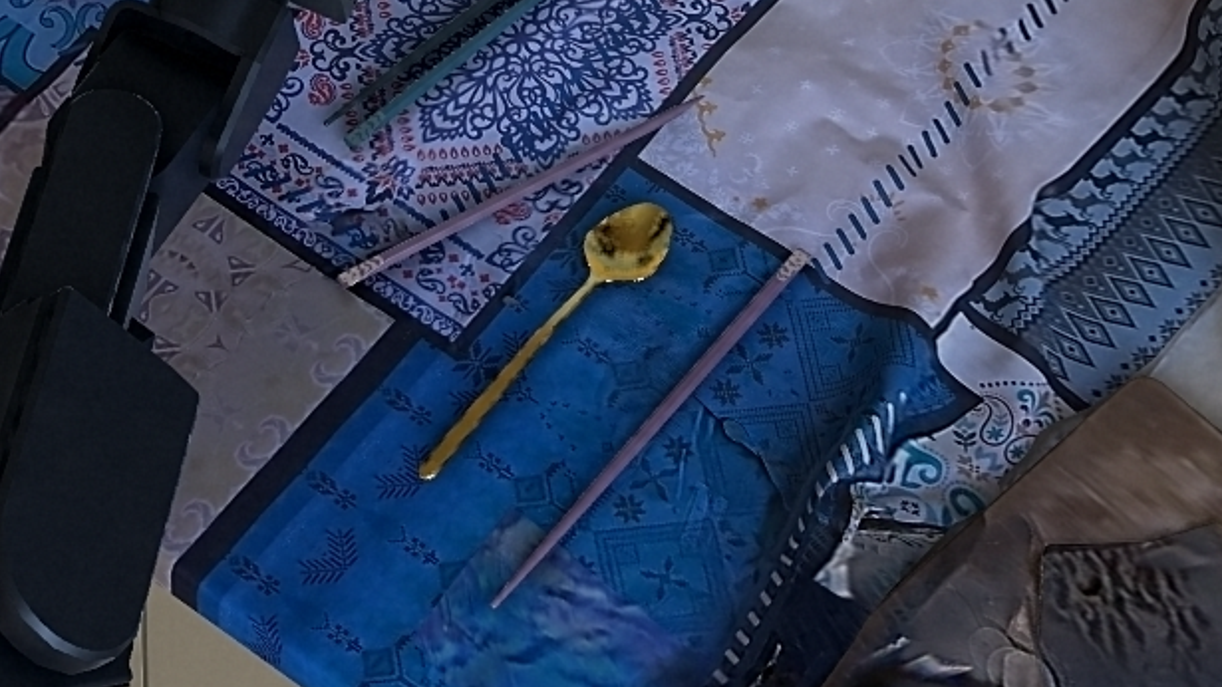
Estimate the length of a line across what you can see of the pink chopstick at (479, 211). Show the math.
Physical span: about 20.3 cm
Endpoints: (338, 283), (703, 98)
Span in the image = sqrt((703 - 338)^2 + (283 - 98)^2) = 409 px
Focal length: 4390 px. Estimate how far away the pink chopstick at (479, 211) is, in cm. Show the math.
Distance = focal length * physical span / span in the image = 4390 * 20.3 / 409 = 217.9 cm
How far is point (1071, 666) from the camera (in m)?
1.887
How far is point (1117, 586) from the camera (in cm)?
190.9
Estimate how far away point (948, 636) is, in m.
1.901
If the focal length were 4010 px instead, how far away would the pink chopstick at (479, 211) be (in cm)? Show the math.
Distance = focal length * physical span / span in the image = 4010 * 20.3 / 409 = 199.0 cm
